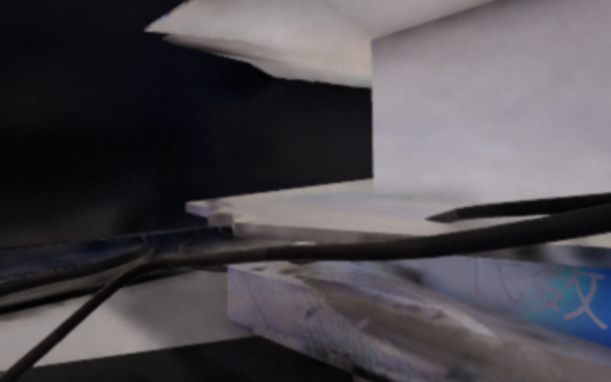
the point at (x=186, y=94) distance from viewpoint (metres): 0.248
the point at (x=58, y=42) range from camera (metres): 0.228
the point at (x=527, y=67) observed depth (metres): 0.090
